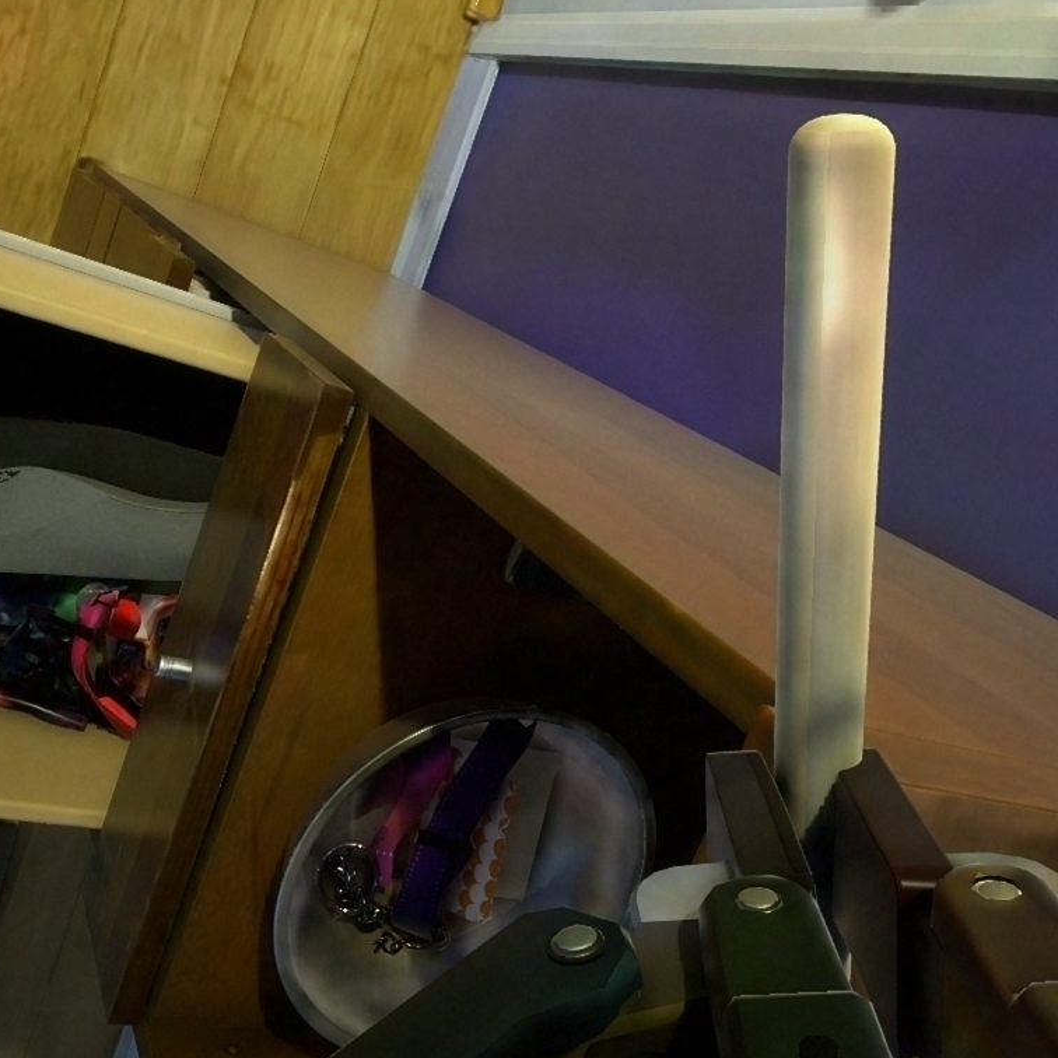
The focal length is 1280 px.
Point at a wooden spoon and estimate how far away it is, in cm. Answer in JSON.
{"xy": [816, 412], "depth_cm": 14.2}
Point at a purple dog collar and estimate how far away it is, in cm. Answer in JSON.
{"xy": [479, 770], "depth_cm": 62.5}
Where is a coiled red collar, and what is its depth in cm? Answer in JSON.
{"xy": [100, 608], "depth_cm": 82.4}
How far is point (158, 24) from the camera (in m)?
1.490
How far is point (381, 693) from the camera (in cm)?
64.5
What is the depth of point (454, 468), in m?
0.499
